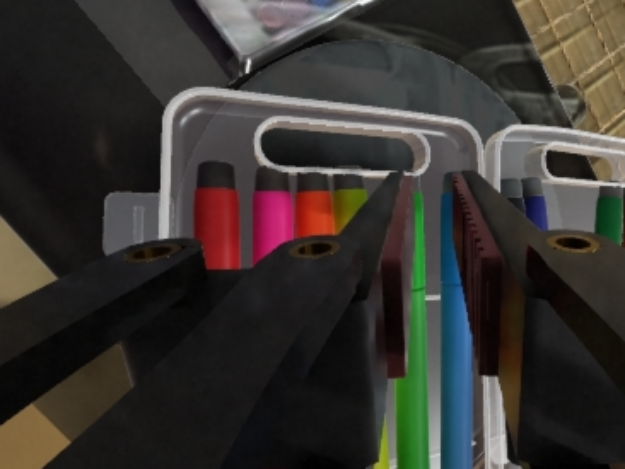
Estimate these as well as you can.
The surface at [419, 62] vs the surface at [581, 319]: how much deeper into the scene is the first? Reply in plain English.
The additional distance from the camera to the surface at [419, 62], beyond the surface at [581, 319], is 11.6 cm.
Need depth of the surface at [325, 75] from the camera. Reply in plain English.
The distance from the camera to the surface at [325, 75] comes out to 14.1 cm.
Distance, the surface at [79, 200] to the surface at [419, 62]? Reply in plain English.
distance from the surface at [79, 200] to the surface at [419, 62] is roughly 12.0 cm
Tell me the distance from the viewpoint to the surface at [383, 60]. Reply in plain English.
Measured from the camera, the surface at [383, 60] is 14.4 cm away.
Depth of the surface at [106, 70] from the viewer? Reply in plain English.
The surface at [106, 70] sits 14.5 cm from the camera.
